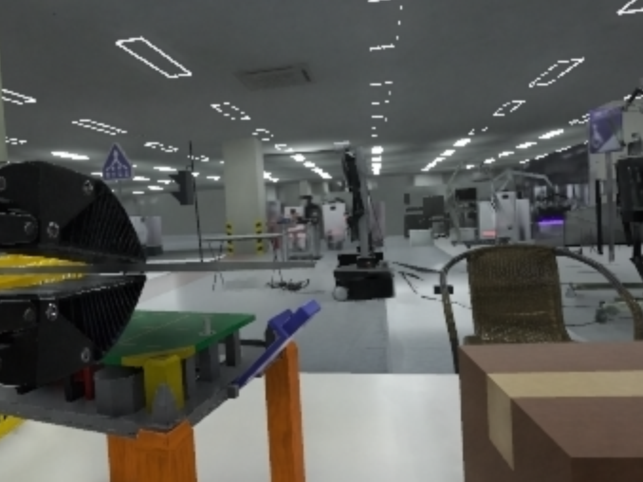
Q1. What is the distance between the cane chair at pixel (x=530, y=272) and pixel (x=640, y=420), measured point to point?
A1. 172.7 cm

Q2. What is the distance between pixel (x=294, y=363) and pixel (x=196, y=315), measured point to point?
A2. 7.5 cm

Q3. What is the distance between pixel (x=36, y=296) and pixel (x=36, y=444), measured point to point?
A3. 44.4 cm

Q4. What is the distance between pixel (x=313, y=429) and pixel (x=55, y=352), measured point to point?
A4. 39.7 cm

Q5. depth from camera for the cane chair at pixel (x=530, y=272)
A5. 184.6 cm

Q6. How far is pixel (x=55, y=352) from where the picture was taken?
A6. 12.7 cm

